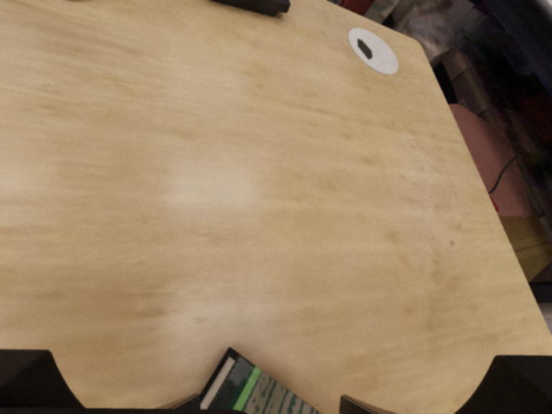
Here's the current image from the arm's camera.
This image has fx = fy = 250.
What is the range offset of the point at 395,154 behind the point at 85,208?
15.3 centimetres
What's the z-distance of the point at 276,152 from the camera?
24.8 centimetres
which is nearer, the point at 282,389 or the point at 57,30
the point at 282,389
